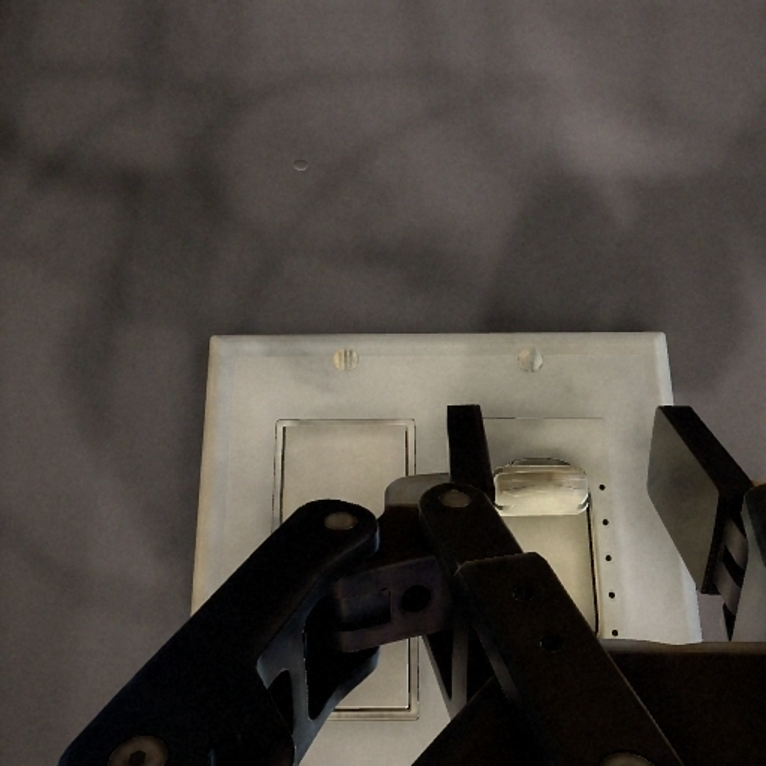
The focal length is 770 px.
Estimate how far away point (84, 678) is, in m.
0.175
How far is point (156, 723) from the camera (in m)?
0.082
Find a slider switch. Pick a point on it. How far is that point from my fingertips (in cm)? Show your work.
Where the fingertips would meet: at (561, 446), depth: about 16.9 cm
Slider switch: at (512, 489), depth: about 17.4 cm
Forward = object depth - fingertip depth = 17.4 - 16.9 = 0.5 cm
Right of the fingertips: about -1.0 cm
Down from the fingertips: about 1.0 cm
Total distance = sqrt(forward^2 + right^2 + down^2) = sqrt(0.5^2 + (-1.0)^2 + 1.0^2) = 1.5 cm
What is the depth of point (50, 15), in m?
0.231
